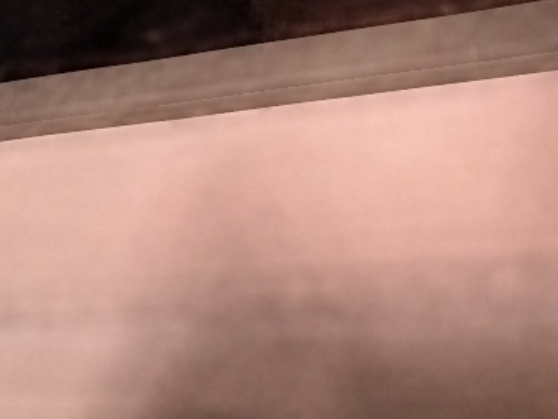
### Give the depth of the spot at (240, 177) relative to the camera. I need it in cm. Number only.
10.9

### please estimate depth for the spot at (68, 33)
I need it in cm. Number only.
12.2

### Tell me the distance from the camera to the spot at (225, 291). I need it in cm. Number only.
10.5

### Camera distance of the spot at (11, 177)? I need it in cm. Number only.
12.2

### The spot at (240, 177) from the spot at (51, 12), distance? I need it in cm. Number only.
4.5

### Roughly how far is the spot at (228, 286) from the spot at (103, 171) in the actual scene? I need it in cm. Number only.
2.8

